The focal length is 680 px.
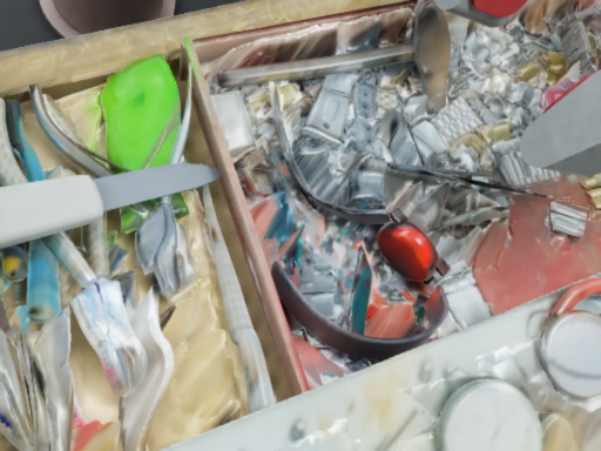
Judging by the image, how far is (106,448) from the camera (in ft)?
0.985

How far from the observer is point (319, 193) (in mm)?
363

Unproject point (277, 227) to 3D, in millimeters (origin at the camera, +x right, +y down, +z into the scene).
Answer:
(-12, 1, 352)

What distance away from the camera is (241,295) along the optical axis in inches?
12.94

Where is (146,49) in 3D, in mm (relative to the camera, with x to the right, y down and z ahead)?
(-83, -94, 366)

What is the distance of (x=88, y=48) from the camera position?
1.176ft

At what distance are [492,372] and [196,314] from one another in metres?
0.140

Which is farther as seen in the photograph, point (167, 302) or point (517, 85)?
point (517, 85)

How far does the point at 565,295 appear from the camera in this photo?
0.295 m

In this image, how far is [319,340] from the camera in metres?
0.332

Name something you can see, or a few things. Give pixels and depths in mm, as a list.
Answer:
- small hammer [429, 14]: 382 mm
- white handled knife [39, 219]: 291 mm
- red tray [298, 382]: 307 mm

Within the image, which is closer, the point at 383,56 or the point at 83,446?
the point at 83,446

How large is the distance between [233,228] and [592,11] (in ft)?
0.850

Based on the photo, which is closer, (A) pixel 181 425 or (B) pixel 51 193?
(B) pixel 51 193

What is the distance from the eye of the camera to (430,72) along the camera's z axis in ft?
1.276

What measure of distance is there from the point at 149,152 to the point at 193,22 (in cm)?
8.4

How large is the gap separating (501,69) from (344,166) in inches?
5.32

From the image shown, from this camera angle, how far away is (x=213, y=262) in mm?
343
